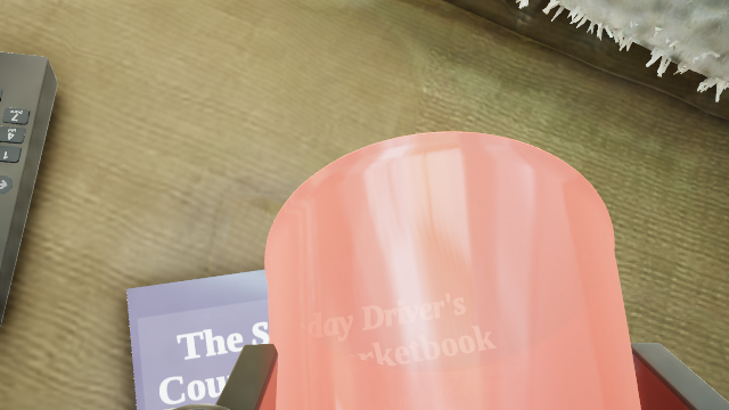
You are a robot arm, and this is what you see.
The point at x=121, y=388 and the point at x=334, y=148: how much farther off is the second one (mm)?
64 millimetres.

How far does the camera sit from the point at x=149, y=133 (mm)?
398 millimetres.

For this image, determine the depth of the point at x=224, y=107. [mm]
412 millimetres.

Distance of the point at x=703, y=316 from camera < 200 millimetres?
No.

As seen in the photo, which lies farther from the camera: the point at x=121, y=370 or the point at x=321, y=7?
The point at x=321, y=7.

